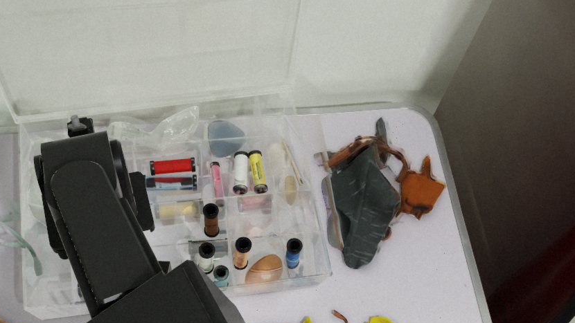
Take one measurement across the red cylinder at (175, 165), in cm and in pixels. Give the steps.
Actual span ≈ 5.6 cm
Endpoints: (150, 168), (195, 164)
Apparent span = √((195 − 150)² + (168 − 164)²) = 45 px
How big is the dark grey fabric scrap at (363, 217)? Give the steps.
Actual span ≈ 11.5 cm
Endpoints: (337, 169), (378, 245)
Apparent span = √((378 − 337)² + (245 − 169)²) = 86 px
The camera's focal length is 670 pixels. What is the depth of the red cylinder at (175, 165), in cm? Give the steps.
Depth = focal length × actual span / apparent span = 670 × 5.6 / 45 = 83.4 cm
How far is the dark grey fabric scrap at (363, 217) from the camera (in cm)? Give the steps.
Depth = focal length × actual span / apparent span = 670 × 11.5 / 86 = 89.6 cm
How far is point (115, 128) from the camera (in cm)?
81.4
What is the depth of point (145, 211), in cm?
66.8
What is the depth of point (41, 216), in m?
0.793
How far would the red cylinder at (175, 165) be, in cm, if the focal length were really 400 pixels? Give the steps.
Depth = focal length × actual span / apparent span = 400 × 5.6 / 45 = 49.8 cm
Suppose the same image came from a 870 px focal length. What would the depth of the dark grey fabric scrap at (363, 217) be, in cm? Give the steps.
Depth = focal length × actual span / apparent span = 870 × 11.5 / 86 = 116.3 cm
